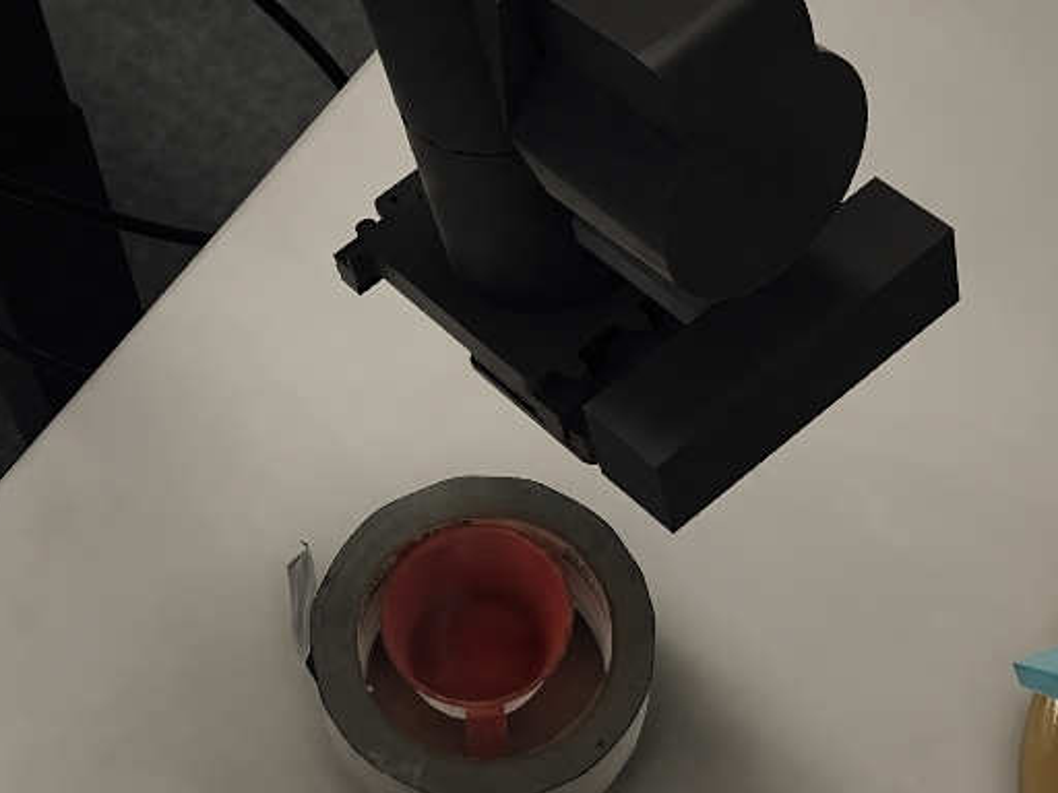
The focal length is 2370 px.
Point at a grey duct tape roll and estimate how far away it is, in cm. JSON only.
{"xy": [416, 785], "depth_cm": 68.3}
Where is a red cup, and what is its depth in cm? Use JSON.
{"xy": [509, 624], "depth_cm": 75.1}
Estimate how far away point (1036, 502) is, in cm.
77.1
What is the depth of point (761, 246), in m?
0.497
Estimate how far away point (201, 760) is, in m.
0.735
